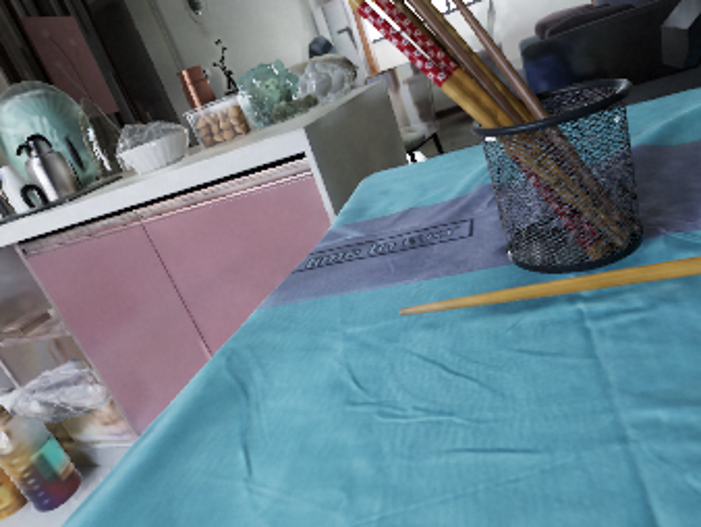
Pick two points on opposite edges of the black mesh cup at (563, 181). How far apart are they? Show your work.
True size: about 8.9 cm
Edges: (498, 198), (632, 164)
Size in the image = sqrt((632 - 498)^2 + (198 - 164)^2) = 138 px
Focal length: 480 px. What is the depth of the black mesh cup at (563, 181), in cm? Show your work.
Depth = focal length * true size / size in the image = 480 * 8.9 / 138 = 31.0 cm
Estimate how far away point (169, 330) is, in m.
1.182
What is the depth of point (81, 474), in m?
1.624
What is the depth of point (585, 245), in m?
0.294
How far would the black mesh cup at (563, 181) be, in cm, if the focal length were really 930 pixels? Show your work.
Depth = focal length * true size / size in the image = 930 * 8.9 / 138 = 60.0 cm
